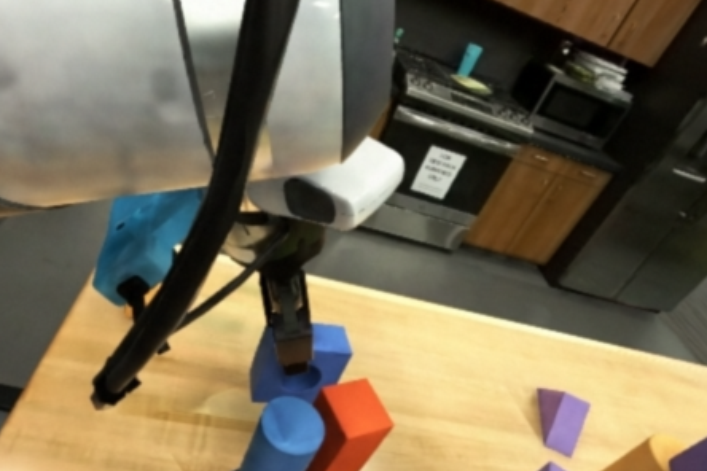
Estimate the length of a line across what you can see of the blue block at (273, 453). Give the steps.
True size ≈ 3.6 cm
Endpoints: (250, 441), (305, 469)
Size in pixels = √((305 - 250)² + (469 - 441)²) = 62 px
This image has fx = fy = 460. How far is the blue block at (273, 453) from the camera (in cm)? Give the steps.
Distance from the camera = focal length × true size / size in pixels = 460 × 3.6 / 62 = 26.7 cm
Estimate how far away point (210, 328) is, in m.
0.547
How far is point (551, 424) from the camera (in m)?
0.584
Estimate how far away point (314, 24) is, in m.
0.131
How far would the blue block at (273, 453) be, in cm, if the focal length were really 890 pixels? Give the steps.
Distance from the camera = focal length × true size / size in pixels = 890 × 3.6 / 62 = 51.7 cm
